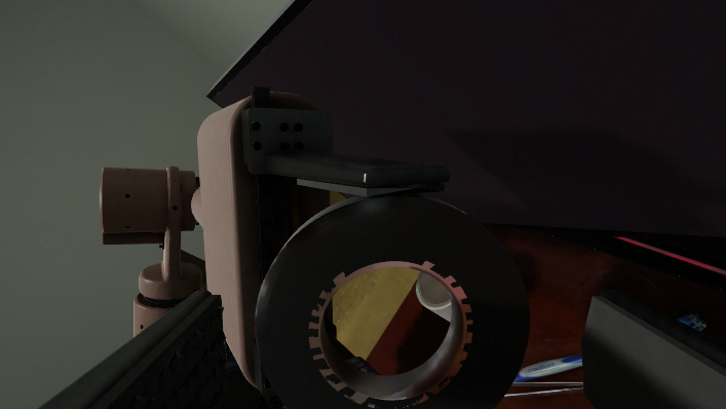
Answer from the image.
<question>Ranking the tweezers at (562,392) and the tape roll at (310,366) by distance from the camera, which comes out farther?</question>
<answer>the tweezers</answer>
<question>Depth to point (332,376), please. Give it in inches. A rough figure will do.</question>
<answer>around 4 in</answer>
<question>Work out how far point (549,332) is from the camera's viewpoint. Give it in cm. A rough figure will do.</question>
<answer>around 43 cm</answer>
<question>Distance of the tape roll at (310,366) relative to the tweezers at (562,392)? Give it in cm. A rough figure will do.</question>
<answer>around 38 cm</answer>
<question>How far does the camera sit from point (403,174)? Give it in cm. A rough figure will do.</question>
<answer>around 9 cm</answer>
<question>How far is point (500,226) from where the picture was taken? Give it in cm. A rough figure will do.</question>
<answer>around 44 cm</answer>
